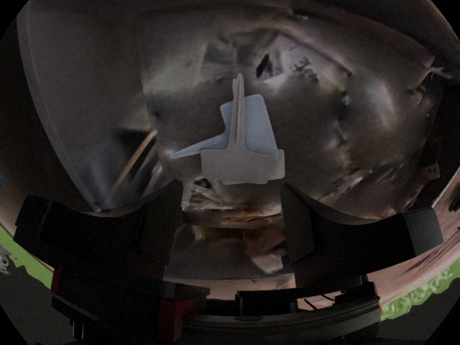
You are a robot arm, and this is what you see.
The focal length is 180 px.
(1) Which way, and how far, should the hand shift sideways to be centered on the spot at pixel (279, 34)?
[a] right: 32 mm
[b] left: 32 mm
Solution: a
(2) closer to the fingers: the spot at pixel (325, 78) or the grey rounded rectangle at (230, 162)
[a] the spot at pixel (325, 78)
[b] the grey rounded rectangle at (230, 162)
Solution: b
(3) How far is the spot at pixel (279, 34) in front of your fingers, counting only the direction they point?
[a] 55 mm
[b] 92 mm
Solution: a
